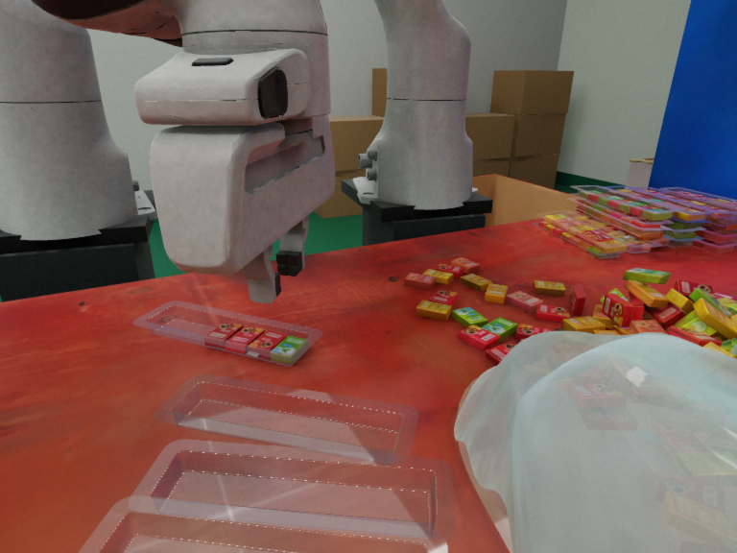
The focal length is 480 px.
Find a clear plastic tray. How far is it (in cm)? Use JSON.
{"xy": [177, 323], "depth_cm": 37.5}
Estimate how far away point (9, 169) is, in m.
0.511
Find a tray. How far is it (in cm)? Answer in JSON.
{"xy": [305, 482], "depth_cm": 22.9}
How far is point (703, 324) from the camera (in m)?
0.321
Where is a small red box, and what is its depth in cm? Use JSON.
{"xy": [475, 334], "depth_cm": 34.9}
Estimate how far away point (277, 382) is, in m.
0.305
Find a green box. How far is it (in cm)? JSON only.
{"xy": [472, 316], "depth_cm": 37.6}
